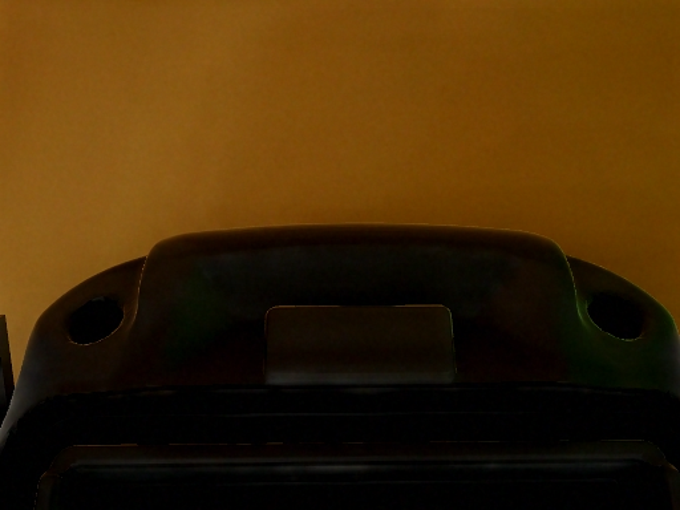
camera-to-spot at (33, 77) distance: 13 centimeters.
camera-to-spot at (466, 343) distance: 7 centimeters.
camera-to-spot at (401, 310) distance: 6 centimeters.
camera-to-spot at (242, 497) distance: 7 centimeters.
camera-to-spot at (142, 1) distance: 14 centimeters.
